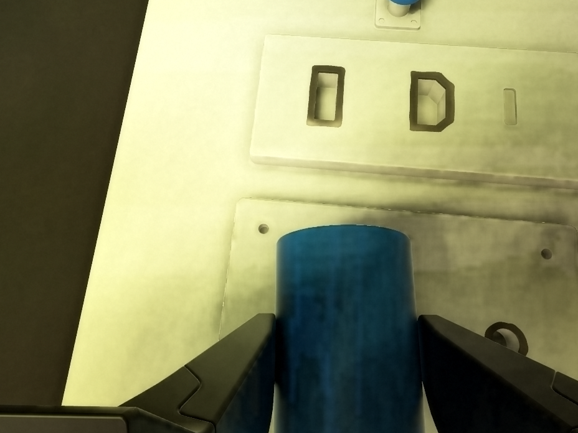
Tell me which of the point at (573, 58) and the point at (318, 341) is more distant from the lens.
the point at (573, 58)
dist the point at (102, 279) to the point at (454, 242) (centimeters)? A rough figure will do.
12 cm
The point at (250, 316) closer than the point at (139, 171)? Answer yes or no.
yes
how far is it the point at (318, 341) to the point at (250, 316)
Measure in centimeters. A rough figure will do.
5 cm
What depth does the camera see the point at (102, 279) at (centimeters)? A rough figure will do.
16 cm
